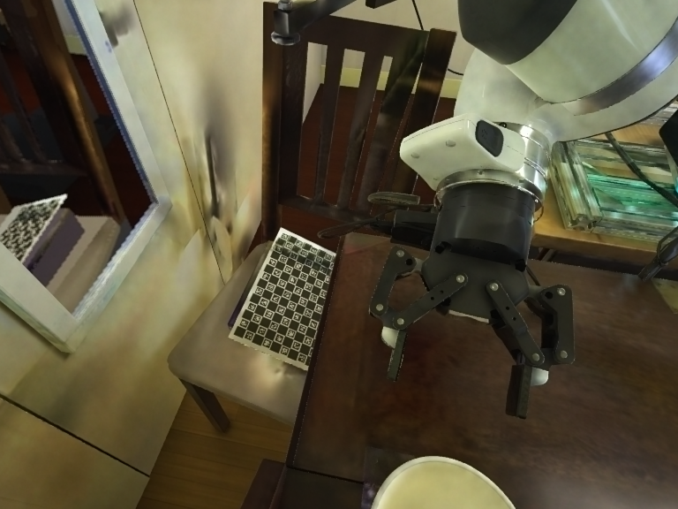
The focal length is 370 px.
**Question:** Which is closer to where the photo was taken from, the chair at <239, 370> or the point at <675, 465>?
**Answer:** The point at <675, 465>.

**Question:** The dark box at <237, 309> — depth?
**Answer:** About 72.6 cm.

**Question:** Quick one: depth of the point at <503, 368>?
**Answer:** About 39.5 cm.

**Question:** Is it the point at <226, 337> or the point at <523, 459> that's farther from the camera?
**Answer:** The point at <226, 337>.

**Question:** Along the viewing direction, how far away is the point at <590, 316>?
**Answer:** About 46.0 cm.

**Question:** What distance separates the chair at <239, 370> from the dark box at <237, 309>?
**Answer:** About 11.8 cm.

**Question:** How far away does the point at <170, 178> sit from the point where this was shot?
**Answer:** About 85.7 cm.

